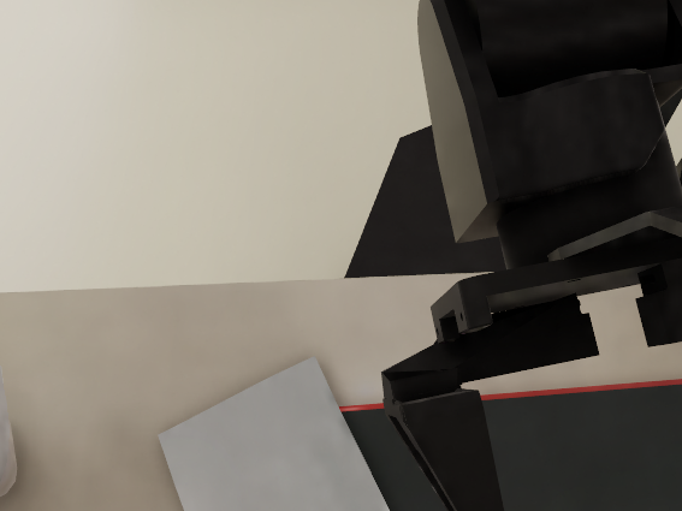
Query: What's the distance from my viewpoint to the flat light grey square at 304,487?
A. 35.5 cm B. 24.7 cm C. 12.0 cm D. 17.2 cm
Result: A. 35.5 cm
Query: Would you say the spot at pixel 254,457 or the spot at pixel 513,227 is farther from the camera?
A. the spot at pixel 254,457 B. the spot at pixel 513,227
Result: A. the spot at pixel 254,457
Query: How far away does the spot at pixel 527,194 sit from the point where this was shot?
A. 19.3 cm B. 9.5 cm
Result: A. 19.3 cm
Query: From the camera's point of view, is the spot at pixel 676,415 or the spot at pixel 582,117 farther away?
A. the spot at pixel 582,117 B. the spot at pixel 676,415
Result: B. the spot at pixel 676,415
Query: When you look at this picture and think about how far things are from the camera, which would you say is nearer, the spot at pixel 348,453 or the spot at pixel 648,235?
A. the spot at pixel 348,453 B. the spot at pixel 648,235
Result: B. the spot at pixel 648,235
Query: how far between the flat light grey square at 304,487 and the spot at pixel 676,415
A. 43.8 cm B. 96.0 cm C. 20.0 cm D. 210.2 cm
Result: C. 20.0 cm
